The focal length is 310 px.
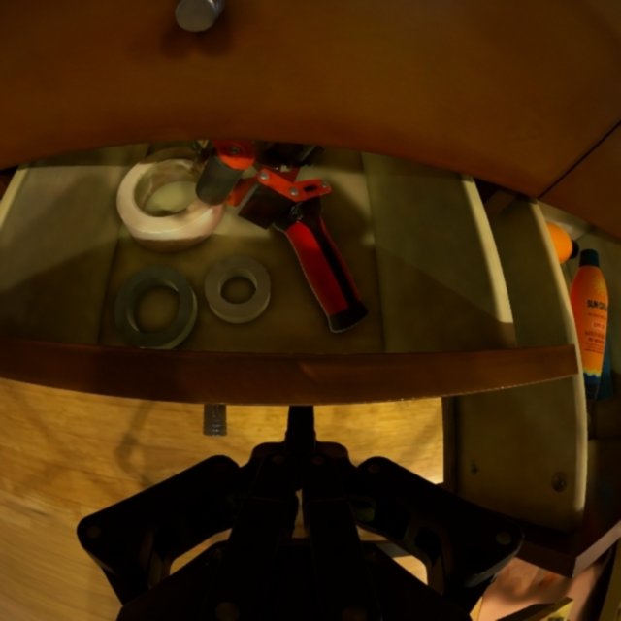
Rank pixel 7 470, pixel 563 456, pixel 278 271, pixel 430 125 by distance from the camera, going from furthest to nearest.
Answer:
pixel 7 470 → pixel 278 271 → pixel 563 456 → pixel 430 125

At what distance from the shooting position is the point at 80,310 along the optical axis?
0.685 ft

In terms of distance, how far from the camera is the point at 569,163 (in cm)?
10.7

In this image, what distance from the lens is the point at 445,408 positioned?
10.87 inches

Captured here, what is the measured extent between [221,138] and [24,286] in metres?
0.158

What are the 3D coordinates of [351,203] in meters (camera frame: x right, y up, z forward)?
(0.047, 0.121, 0.331)

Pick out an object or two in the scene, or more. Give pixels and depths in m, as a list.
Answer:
- red packing tape gun (299, 204): 0.248 m

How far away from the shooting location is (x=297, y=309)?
0.282m

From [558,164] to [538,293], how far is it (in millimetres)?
91

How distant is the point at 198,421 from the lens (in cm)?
94.2

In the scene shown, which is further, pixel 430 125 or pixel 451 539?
pixel 430 125

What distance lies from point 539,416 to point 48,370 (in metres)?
0.262

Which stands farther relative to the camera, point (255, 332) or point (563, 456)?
point (255, 332)

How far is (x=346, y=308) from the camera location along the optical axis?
0.259m

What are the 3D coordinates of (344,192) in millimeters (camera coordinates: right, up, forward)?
(40, 136, 334)

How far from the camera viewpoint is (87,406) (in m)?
0.879

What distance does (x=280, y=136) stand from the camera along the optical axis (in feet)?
0.372

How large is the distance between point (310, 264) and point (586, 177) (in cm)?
21.7
